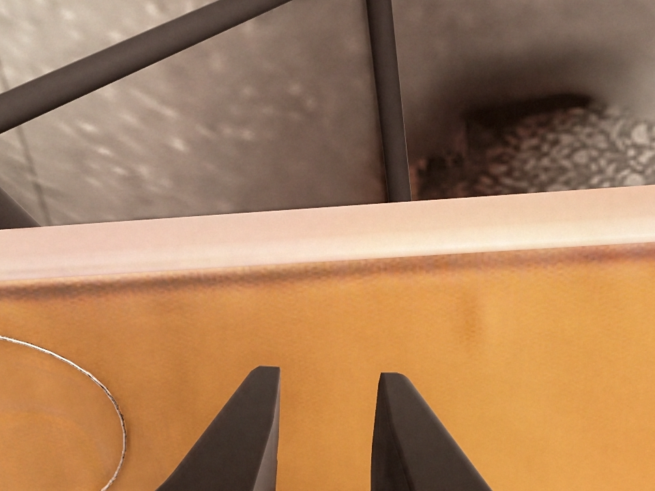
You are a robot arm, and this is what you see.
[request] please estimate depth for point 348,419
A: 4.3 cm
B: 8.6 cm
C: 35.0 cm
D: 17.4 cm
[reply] D
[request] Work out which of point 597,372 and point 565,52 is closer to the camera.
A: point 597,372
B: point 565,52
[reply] A
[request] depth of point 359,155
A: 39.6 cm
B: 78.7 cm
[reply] B
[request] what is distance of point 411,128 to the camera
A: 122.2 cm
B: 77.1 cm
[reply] B
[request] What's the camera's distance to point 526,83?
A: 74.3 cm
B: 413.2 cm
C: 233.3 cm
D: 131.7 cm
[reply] A
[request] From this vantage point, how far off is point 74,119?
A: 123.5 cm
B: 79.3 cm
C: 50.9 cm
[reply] B
